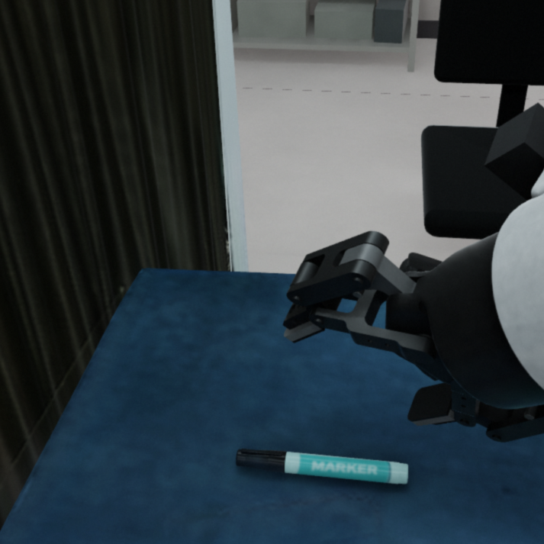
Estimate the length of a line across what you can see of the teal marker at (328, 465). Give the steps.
True size ≈ 10.1 cm
Endpoints: (284, 461), (408, 474)
Apparent size = sqrt((408 - 284)^2 + (474 - 461)^2) = 125 px
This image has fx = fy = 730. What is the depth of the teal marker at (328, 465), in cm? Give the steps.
Distance from the camera = focal length * true size / apparent size = 730 * 10.1 / 125 = 59.0 cm
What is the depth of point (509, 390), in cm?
29.1
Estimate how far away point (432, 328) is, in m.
0.309
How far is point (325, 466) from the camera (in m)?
0.598
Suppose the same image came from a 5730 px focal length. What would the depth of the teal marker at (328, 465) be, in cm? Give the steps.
Distance from the camera = focal length * true size / apparent size = 5730 * 10.1 / 125 = 463.0 cm
